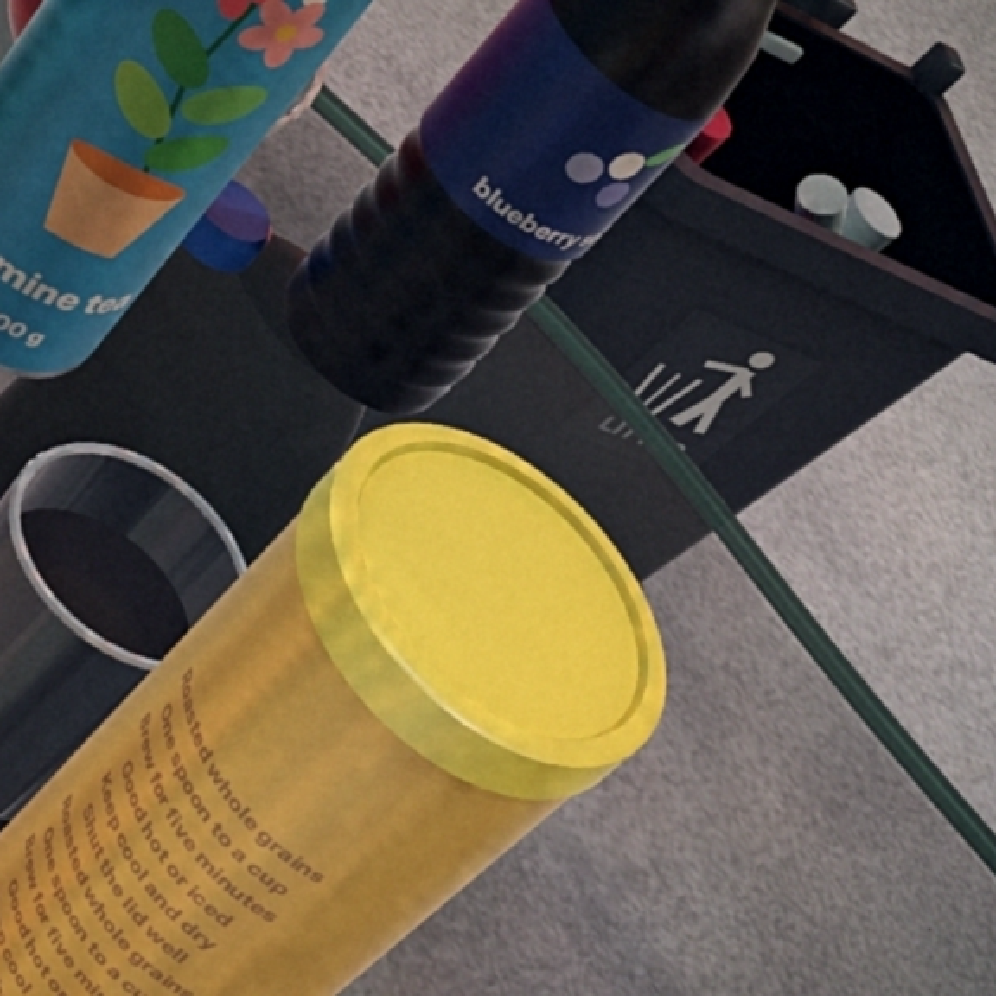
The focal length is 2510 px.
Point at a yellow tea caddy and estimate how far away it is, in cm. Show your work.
Pixel: (237, 817)
Edge pixels: (140, 683), (411, 931)
Size in pixels = √((411 - 140)² + (931 - 683)²) = 367 px
Actual size ≈ 6.3 cm
Depth = focal length · actual size / size in pixels = 2510 · 6.3 / 367 = 43.1 cm
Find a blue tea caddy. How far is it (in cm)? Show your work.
Pixel: (18, 239)
Edge pixels: (8, 51), (205, 208)
Size in pixels = √((205 - 8)² + (208 - 51)²) = 252 px
Actual size ≈ 6.4 cm
Depth = focal length · actual size / size in pixels = 2510 · 6.4 / 252 = 63.7 cm
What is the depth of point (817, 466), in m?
1.694
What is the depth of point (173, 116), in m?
0.618
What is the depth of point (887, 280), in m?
1.165
